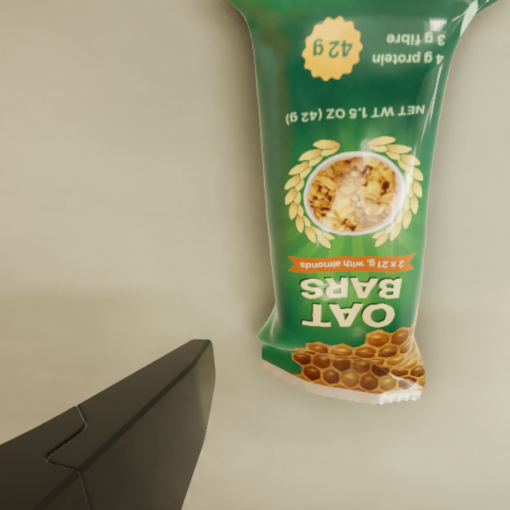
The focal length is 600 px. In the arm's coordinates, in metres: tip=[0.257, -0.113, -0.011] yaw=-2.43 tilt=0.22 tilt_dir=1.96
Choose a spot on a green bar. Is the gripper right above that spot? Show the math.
Green bar: pixel (344, 168)
Where the gripper would land: (371, 255)
Gap right in the image ≈ -0.007 m
Gap up in the image ≈ 0.026 m
Image right, in the arm's axes = (cos(yaw), sin(yaw)) = (cos(-2.43), sin(-2.43)) = (-0.757, -0.653)
Image up, in the arm's axes = (-sin(yaw), cos(yaw)) = (0.653, -0.757)
Move = gap right × image right + gap up × image up = -0.007 × (-0.757, -0.653) + 0.026 × (0.653, -0.757) = (0.022, -0.015) m
Target = tip + move = (0.257, -0.113) + (0.022, -0.015) = (0.279, -0.128) m
Distance to move = √(0.022² + (-0.015)²) = 0.027 m
Lined up (within 0.02 m)? 0.027 ≥ 0.02, so no
